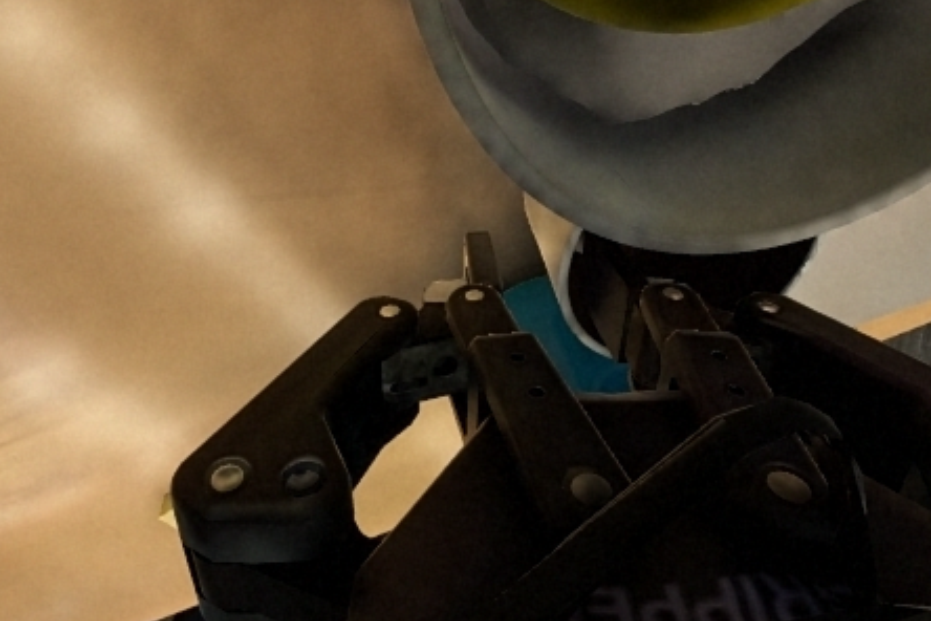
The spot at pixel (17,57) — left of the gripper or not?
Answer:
yes
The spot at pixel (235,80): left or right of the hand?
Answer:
left
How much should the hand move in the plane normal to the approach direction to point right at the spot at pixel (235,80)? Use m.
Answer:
left 0.088 meters, then up 0.049 meters
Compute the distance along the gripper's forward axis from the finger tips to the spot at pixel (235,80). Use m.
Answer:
~0.024 meters
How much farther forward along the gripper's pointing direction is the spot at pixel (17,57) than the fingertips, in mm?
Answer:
~16 millimeters
